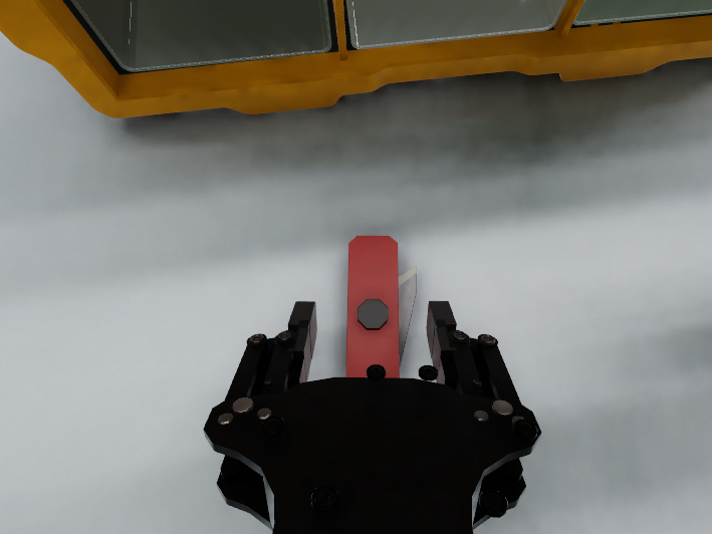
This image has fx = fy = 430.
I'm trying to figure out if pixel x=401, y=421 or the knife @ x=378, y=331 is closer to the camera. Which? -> pixel x=401, y=421
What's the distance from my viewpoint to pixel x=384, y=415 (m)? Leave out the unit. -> 0.117
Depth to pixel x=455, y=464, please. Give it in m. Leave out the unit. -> 0.102
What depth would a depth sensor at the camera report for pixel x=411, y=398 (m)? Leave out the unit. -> 0.122
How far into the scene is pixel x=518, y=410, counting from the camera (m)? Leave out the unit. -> 0.118
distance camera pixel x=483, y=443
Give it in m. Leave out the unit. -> 0.108
